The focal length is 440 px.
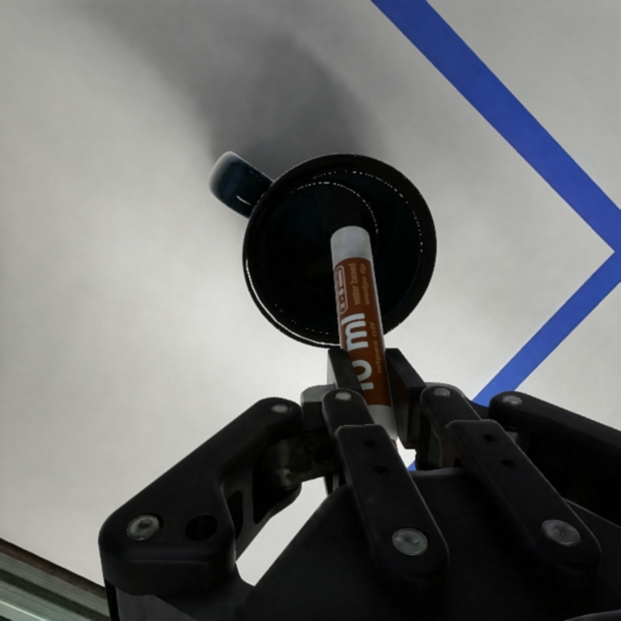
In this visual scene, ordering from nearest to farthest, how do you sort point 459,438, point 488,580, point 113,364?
point 488,580, point 459,438, point 113,364

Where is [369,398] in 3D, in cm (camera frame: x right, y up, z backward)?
(2.0, -3.0, -15.1)

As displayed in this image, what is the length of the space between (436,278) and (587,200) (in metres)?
0.127

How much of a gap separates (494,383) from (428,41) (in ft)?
0.863

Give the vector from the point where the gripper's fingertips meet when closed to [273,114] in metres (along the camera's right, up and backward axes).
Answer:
(-0.045, 0.156, -0.120)

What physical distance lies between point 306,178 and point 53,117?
0.185 meters

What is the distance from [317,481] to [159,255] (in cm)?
22.9

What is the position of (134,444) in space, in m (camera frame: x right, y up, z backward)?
(-0.142, -0.109, -0.353)

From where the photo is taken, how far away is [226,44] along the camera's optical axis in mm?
278

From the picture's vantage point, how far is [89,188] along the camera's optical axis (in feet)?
0.969

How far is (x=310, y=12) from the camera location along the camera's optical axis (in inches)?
10.93

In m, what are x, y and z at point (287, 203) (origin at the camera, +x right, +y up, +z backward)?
(-0.015, 0.073, -0.297)

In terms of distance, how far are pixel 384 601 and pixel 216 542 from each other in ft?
0.094

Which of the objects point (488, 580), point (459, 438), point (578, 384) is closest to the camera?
point (488, 580)

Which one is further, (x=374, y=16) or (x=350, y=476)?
(x=374, y=16)

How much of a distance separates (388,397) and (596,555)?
0.087 m

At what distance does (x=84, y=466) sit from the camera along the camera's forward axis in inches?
13.94

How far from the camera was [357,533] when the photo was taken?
80 millimetres

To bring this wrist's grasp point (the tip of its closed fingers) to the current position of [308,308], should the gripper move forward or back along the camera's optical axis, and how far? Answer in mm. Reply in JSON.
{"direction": "forward", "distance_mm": 104}

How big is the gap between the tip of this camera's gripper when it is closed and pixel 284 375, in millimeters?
182

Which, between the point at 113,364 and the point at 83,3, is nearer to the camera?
the point at 83,3

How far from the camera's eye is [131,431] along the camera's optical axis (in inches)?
13.74

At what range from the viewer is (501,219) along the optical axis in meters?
0.327

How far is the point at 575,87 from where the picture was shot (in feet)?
1.001

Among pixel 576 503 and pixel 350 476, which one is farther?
pixel 576 503

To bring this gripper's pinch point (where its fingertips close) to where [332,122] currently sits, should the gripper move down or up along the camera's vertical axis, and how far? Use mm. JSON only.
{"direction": "up", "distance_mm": 152}

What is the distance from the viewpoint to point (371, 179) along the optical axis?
22.2 cm
